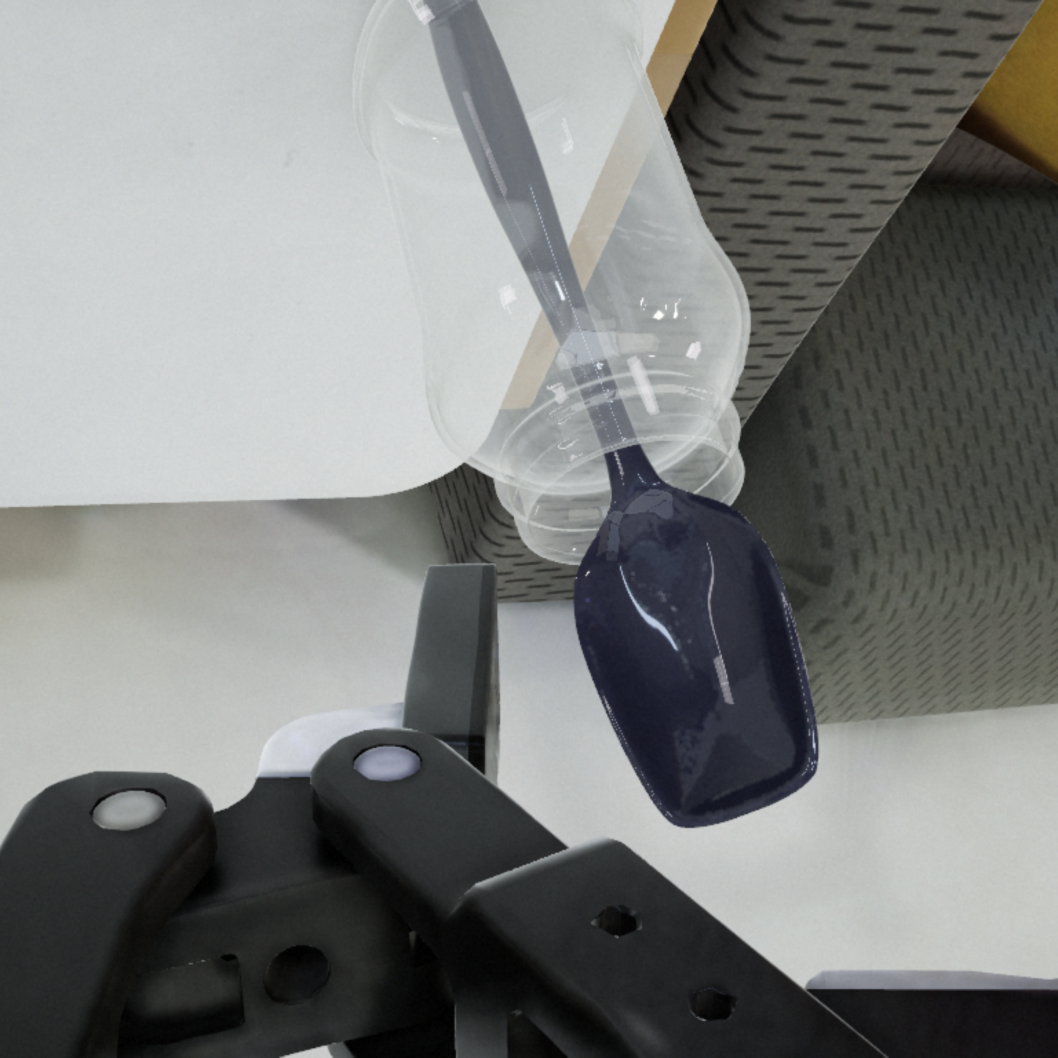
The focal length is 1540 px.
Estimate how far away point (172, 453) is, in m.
0.608
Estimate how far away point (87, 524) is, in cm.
85.4
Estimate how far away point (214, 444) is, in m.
0.609
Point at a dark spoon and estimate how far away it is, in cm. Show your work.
Location: (696, 571)
Endpoints: (587, 663), (787, 596)
Apparent size = √((787 − 587)² + (663 − 596)²) = 211 px
True size ≈ 5.3 cm
Depth = focal length × true size / apparent size = 1540 × 5.3 / 211 = 38.7 cm
